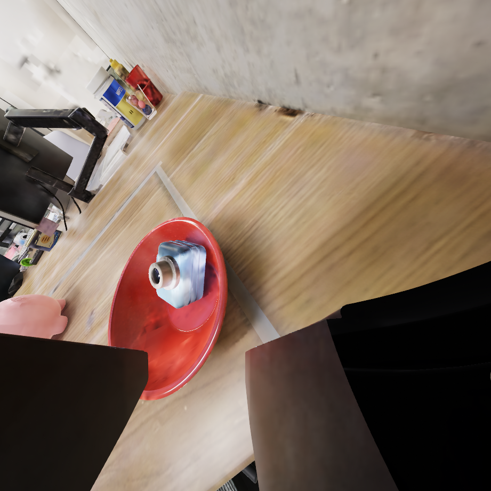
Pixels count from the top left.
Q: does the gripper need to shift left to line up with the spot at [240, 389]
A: no
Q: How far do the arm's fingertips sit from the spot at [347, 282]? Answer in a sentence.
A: The gap from the gripper tips to the spot at [347, 282] is around 12.8 centimetres.
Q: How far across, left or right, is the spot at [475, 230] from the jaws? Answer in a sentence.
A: To be in line with the spot at [475, 230], the fingertips should slide 17.5 centimetres right.
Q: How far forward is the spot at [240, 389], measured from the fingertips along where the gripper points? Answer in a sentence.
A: Depth-wise, along the approach, the spot at [240, 389] lies in front of the fingers by 7.5 centimetres.
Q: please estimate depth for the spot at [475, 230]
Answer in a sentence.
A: From the viewpoint of this photo, the spot at [475, 230] is 10.8 centimetres away.
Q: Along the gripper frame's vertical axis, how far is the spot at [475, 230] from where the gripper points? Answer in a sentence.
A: From the hand camera's perspective, the spot at [475, 230] is offset from the gripper centerline by 4.9 centimetres up.
